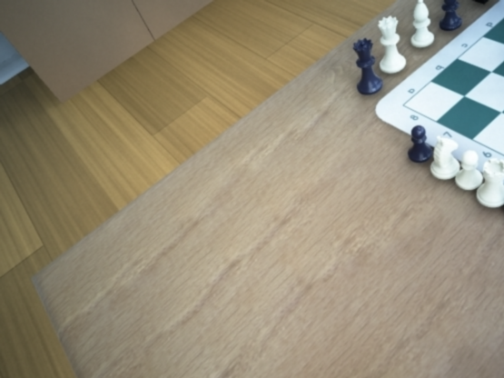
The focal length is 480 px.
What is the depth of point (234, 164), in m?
0.466
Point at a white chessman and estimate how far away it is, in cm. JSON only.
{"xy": [391, 54], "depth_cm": 46.8}
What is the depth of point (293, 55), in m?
1.820
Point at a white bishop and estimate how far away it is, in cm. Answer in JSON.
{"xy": [422, 40], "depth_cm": 48.5}
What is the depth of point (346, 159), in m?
0.431
